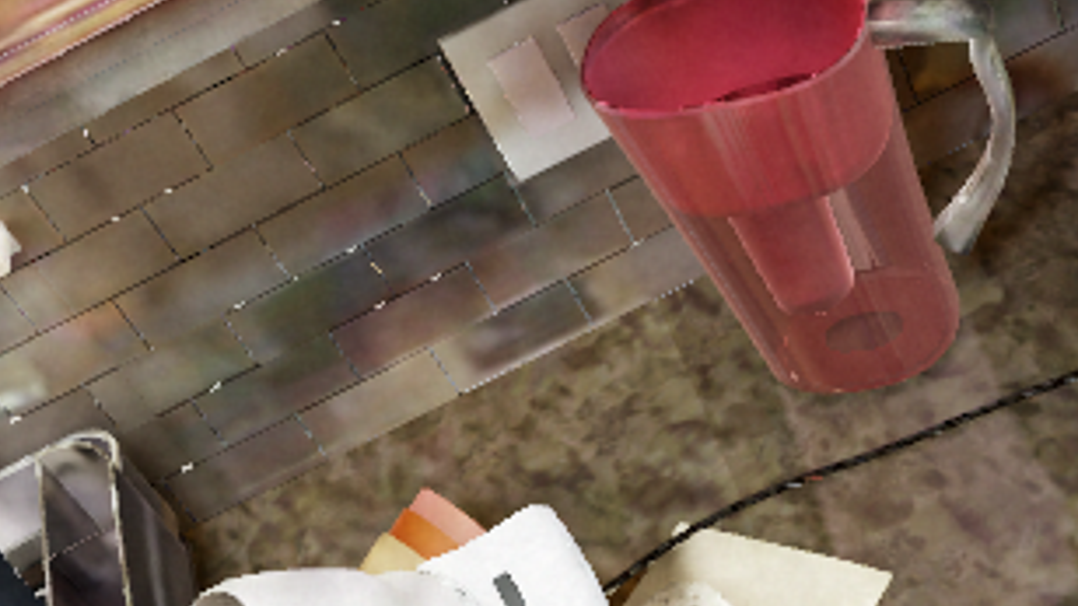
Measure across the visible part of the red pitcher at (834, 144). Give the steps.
Actual size ≈ 20.2 cm
Edges: (689, 244), (993, 36)
Size in the image = √((993 − 689)² + (244 − 36)²) = 368 px
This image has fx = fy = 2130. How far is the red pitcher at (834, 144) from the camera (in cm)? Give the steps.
Depth = focal length × actual size ÷ size in the image = 2130 × 20.2 ÷ 368 = 116.9 cm
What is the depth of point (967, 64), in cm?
132.4
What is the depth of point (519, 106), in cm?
126.3
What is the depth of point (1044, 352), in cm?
122.2
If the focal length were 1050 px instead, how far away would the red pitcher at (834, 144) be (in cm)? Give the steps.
Depth = focal length × actual size ÷ size in the image = 1050 × 20.2 ÷ 368 = 57.6 cm
